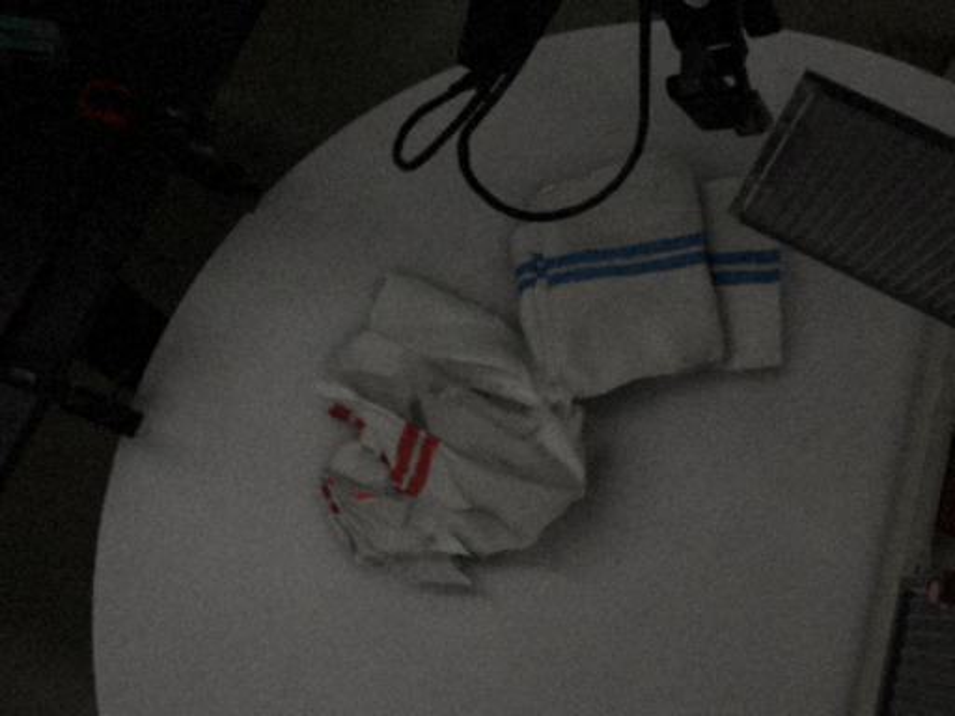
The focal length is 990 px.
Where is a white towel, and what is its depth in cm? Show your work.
Location: (497, 416)
Edge pixels: (365, 564), (520, 333)
Apparent size = sqrt((520 - 365)^2 + (564 - 333)^2) = 278 px
Actual size: about 20.8 cm
Distance from the camera = focal length * actual size / apparent size = 990 * 20.8 / 278 = 74.1 cm
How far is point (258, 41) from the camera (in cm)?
166.8
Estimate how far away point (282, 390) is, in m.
0.772
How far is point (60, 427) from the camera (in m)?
1.524
